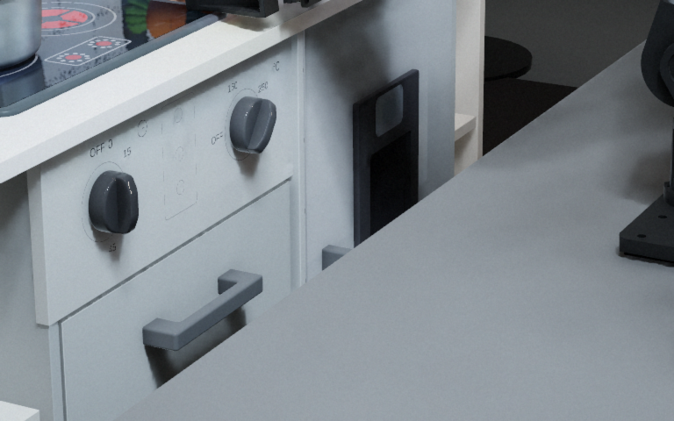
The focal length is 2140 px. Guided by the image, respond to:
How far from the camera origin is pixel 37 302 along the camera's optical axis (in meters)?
1.333

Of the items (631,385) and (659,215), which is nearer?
(631,385)

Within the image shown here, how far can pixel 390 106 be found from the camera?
5.618ft

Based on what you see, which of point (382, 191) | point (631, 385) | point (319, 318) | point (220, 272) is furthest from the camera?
point (382, 191)

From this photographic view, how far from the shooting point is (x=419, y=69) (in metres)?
1.767

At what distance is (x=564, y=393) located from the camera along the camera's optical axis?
1218 mm

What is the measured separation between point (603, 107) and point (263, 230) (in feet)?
1.048

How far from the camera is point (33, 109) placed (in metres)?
1.336

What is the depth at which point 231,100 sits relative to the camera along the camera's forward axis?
1495mm

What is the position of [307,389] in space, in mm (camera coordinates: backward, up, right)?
(-1225, -103, -17)

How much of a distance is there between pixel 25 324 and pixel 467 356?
0.285 metres

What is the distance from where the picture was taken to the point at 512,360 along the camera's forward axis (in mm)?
1261

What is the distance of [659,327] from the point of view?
130.4 centimetres

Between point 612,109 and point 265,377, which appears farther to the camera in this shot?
point 612,109

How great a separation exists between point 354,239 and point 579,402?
51.9 centimetres

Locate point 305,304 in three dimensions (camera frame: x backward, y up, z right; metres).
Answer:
(-1.341, -0.059, -0.019)

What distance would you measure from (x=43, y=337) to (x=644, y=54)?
43.5 centimetres
